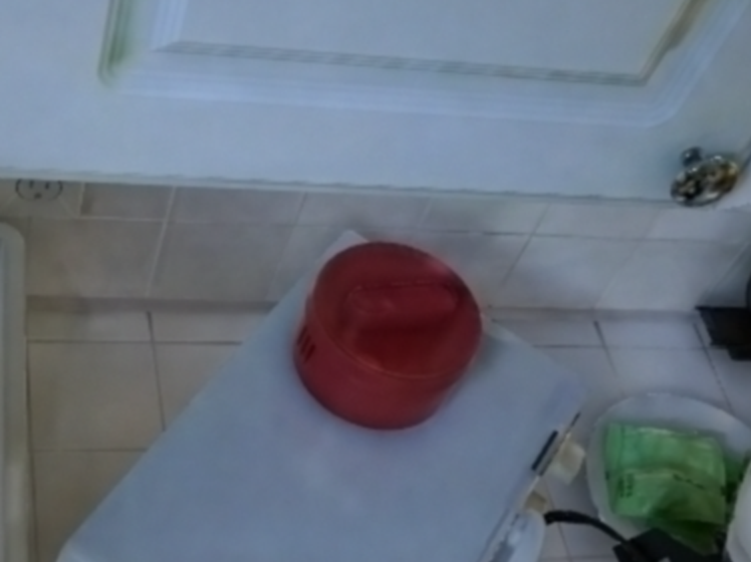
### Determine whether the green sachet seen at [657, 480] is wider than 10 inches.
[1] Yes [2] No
[2] No

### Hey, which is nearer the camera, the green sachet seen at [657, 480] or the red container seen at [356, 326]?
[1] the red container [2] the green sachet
[1] the red container

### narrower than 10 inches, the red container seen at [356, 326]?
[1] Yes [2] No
[1] Yes

